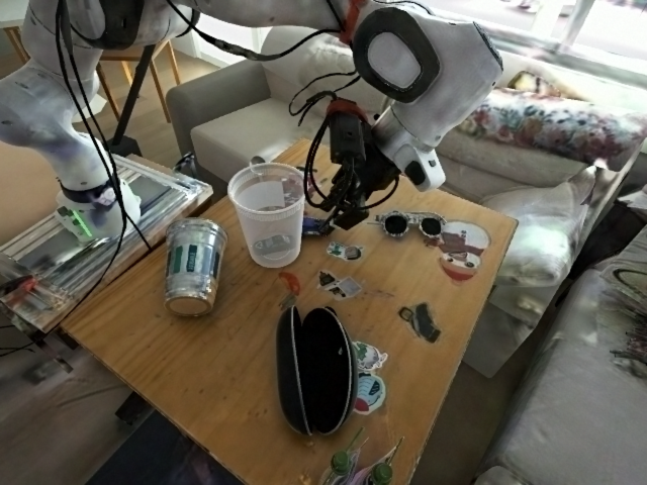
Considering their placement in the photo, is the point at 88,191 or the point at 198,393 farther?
the point at 88,191

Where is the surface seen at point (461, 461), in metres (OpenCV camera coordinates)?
(0.467, 0.741, 1.256)

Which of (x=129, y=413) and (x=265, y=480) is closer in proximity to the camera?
(x=265, y=480)

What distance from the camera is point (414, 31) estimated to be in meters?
0.425

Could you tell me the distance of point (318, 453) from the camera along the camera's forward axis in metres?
0.428

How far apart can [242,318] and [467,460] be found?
112.7 centimetres

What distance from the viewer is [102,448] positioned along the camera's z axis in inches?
49.65

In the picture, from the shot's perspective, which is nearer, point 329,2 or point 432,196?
point 329,2

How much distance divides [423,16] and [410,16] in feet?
0.063

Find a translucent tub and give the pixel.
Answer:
(276, 231)

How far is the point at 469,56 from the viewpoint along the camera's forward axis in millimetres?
425

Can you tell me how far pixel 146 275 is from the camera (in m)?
0.596

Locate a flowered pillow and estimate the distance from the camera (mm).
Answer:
(589, 133), 1342 mm

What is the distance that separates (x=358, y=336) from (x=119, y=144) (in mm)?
1101

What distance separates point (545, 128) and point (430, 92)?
1230 millimetres

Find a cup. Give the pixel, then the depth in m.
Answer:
(185, 259), 0.521 m

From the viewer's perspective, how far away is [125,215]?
644 mm

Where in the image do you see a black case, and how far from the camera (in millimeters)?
[305, 381], 481 millimeters

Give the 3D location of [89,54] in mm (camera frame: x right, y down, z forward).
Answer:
(-394, -317, 624)

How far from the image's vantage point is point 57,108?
0.697 metres

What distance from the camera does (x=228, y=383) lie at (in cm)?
48.1
